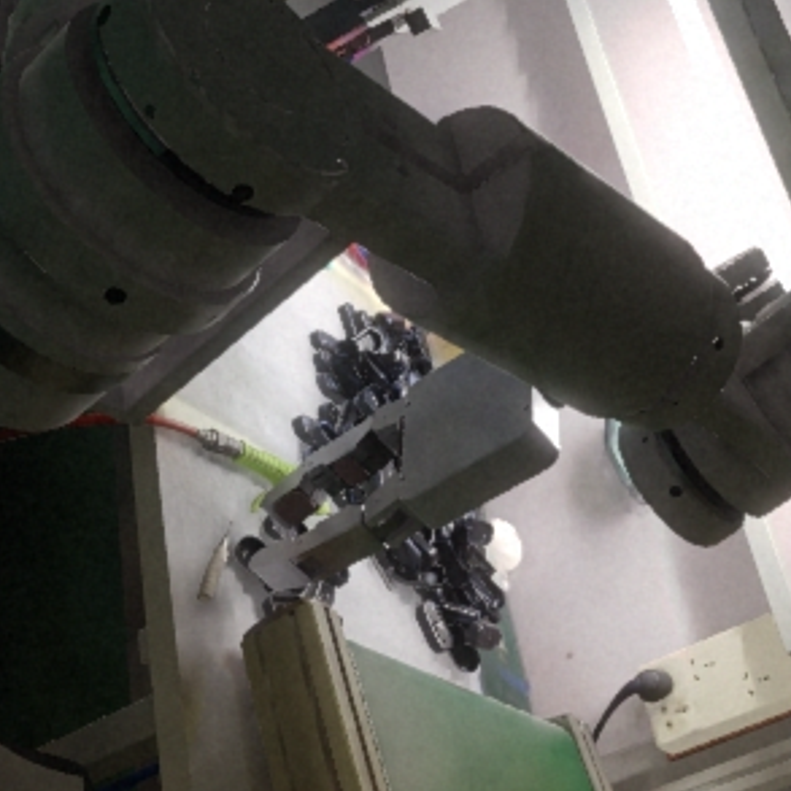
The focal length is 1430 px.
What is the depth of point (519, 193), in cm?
54.9
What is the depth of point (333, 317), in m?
1.629
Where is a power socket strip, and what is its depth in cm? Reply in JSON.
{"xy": [738, 665], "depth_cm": 147.5}
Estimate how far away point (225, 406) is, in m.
1.334
